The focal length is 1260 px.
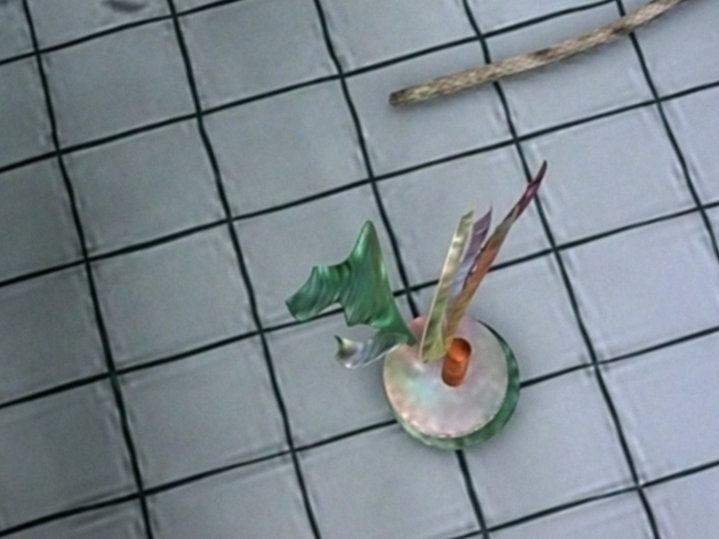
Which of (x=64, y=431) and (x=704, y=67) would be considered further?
(x=704, y=67)

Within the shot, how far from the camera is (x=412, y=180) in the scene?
41.0 centimetres

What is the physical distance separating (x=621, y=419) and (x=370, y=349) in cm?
10.1

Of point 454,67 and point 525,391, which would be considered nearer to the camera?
point 525,391

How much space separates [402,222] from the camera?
1.331 ft

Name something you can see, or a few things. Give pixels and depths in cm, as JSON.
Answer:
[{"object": "rope", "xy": [605, 33], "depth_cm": 41.4}]

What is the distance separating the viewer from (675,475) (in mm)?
383

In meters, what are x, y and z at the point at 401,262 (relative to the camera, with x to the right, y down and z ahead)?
(0.013, -0.002, 0.402)

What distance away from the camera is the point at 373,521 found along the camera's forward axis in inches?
14.96

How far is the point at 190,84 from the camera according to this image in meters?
0.42

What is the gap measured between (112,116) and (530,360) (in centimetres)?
15.9

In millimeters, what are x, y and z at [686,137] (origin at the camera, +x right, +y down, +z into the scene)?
(106, -43, 412)

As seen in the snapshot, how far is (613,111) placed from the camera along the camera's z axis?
415 mm

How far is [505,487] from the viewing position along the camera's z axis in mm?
382

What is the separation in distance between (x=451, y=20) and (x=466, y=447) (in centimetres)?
14.4

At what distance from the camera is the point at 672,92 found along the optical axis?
41.7cm

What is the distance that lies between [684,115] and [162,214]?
6.80 inches
